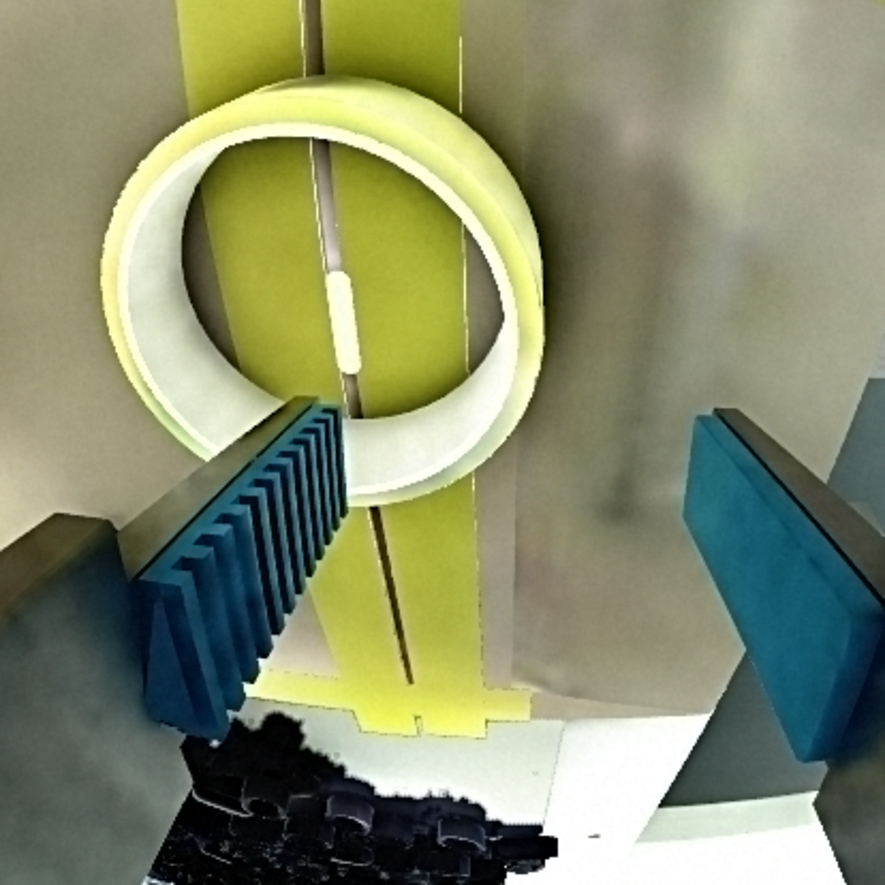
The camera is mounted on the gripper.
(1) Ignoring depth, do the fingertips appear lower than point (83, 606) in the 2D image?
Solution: no
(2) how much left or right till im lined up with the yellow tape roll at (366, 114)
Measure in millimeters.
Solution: left by 23 mm
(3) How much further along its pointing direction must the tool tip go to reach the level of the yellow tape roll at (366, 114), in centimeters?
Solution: 1.5 cm
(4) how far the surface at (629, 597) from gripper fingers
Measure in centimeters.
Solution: 12.2 cm
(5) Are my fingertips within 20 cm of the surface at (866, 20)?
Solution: yes
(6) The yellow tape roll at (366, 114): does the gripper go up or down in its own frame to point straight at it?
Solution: up
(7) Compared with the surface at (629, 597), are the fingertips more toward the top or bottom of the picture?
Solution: top
